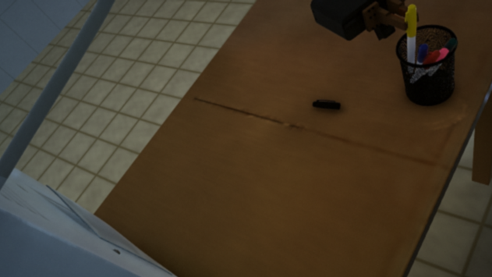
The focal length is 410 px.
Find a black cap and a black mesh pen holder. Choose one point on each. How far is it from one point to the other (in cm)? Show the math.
Black cap: at (327, 104), depth: about 76.0 cm
Black mesh pen holder: at (419, 94), depth: about 71.2 cm
Difference in the image plane: about 15.4 cm
Depth difference = 76.0 - 71.2 = 4.8 cm
Distance = sqrt(difference in the image plane^2 + depth difference^2) = sqrt(15.4^2 + 4.8^2) = 16.1 cm
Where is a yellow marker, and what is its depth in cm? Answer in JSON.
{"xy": [412, 58], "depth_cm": 65.1}
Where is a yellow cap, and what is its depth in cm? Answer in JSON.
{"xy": [411, 27], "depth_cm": 59.3}
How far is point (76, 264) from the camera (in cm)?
29.5
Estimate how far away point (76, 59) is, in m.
0.23
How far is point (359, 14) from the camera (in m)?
0.62
